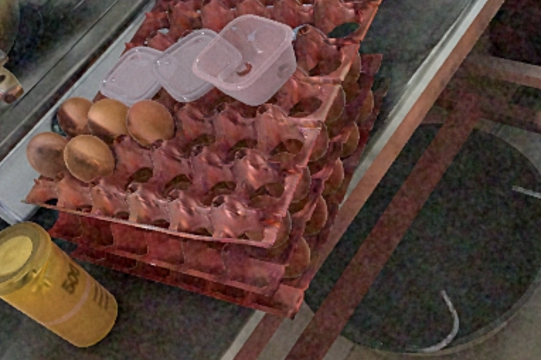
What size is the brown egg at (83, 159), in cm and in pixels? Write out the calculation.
Real size: about 4.1 cm
Opposite edges: (66, 165), (110, 150)
Size in the image = sqrt((110 - 66)^2 + (165 - 150)^2) = 46 px
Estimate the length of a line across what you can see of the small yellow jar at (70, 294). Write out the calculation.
Real size: about 6.3 cm
Opposite edges: (43, 325), (89, 275)
Size in the image = sqrt((89 - 43)^2 + (325 - 275)^2) = 68 px
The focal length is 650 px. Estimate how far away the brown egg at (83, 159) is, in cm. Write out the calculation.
Distance from the camera = focal length * real size / size in the image = 650 * 4.1 / 46 = 57.9 cm
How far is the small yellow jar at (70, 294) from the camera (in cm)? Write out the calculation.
Distance from the camera = focal length * real size / size in the image = 650 * 6.3 / 68 = 60.2 cm
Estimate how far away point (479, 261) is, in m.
1.482
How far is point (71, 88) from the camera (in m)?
0.802
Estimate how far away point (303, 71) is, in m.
0.589
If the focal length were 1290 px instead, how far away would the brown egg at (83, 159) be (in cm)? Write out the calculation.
Distance from the camera = focal length * real size / size in the image = 1290 * 4.1 / 46 = 115.0 cm
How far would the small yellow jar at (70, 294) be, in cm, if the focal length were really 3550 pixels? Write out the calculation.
Distance from the camera = focal length * real size / size in the image = 3550 * 6.3 / 68 = 328.9 cm
